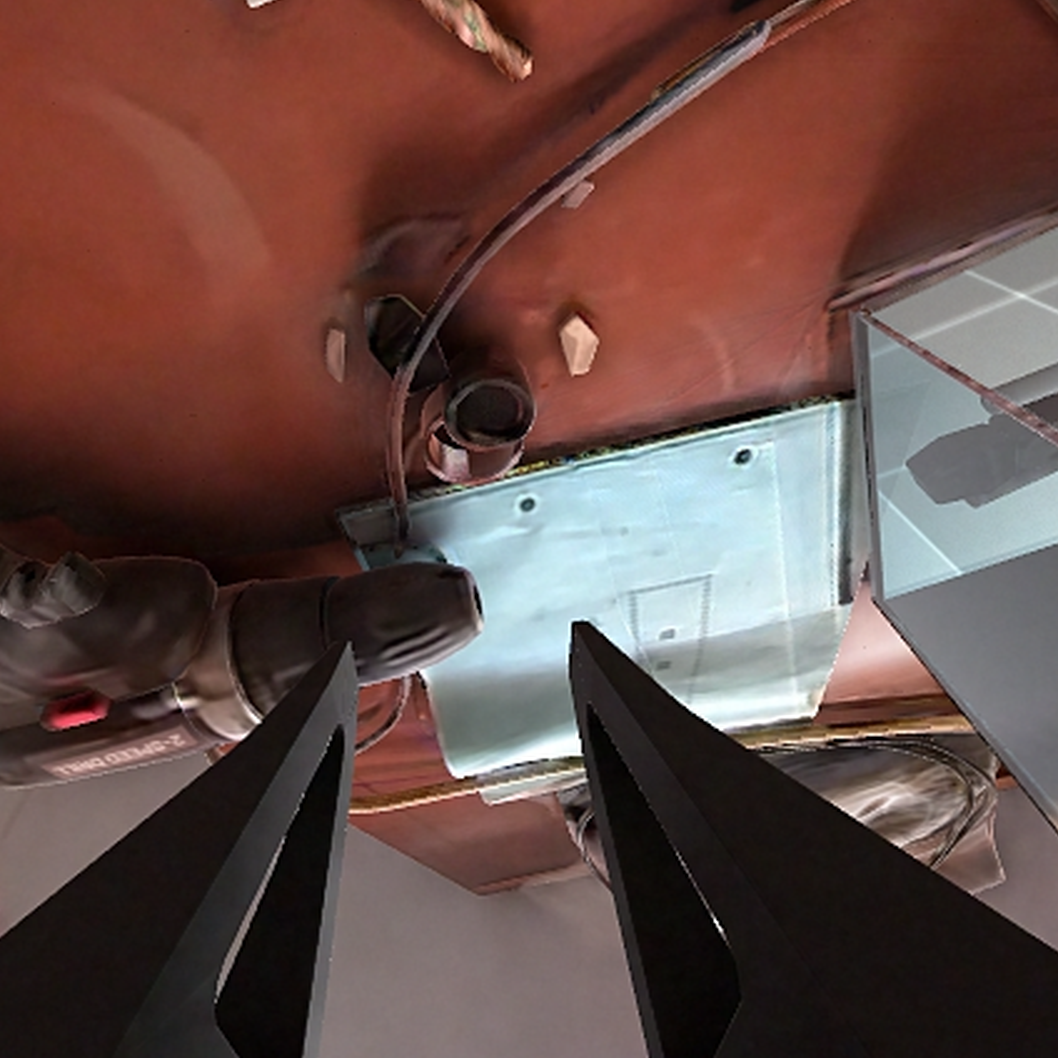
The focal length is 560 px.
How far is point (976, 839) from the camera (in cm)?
35.0
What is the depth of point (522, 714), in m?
0.255
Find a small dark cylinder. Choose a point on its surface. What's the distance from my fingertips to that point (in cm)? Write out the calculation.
Where the fingertips would meet: at (461, 658), depth ≈ 11.0 cm
Small dark cylinder: at (475, 412), depth ≈ 15.1 cm
Ahead = object depth − fingertip depth = 15.1 − 11.0 = 4.1 cm
Right of the fingertips ≈ 0.4 cm
Down from the fingertips ≈ -5.4 cm
Total distance = √(ahead² + right² + down²) = √(4.1² + 0.4² + (-5.4)²) = 6.8 cm
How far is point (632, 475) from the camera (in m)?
0.184
